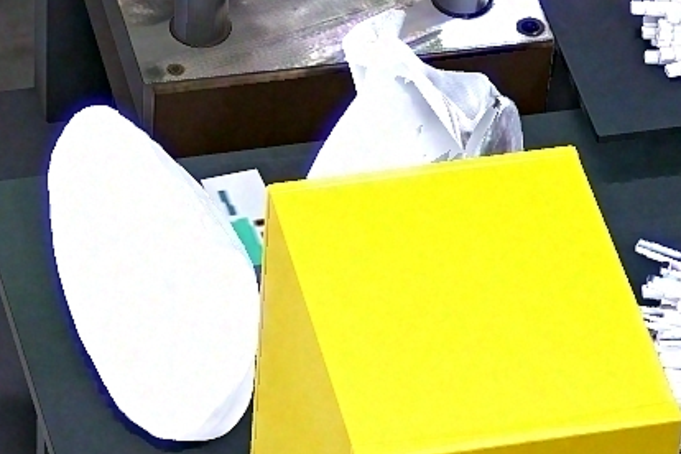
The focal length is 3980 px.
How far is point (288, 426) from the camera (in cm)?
199.0
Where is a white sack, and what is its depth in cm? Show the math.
Position in the image: (122, 252)
Edge pixels: (70, 313), (235, 231)
Size in the image = √((235 - 70)² + (313 - 231)²) = 184 px
Actual size ≈ 13.8 cm
Distance from the camera = focal length · actual size / size in the image = 3980 · 13.8 / 184 = 298.5 cm
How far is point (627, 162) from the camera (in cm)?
295.5
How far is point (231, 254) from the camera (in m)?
2.797
